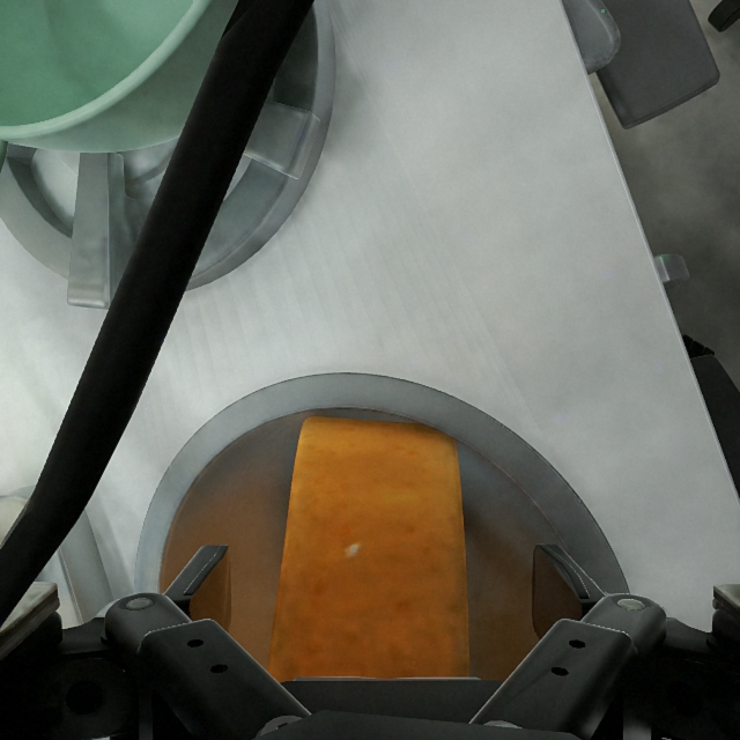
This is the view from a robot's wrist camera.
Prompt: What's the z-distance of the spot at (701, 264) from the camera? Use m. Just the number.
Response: 0.954

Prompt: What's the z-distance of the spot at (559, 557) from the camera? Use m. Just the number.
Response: 0.153

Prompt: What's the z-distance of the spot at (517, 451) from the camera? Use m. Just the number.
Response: 0.185

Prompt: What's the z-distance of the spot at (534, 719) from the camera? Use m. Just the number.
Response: 0.080

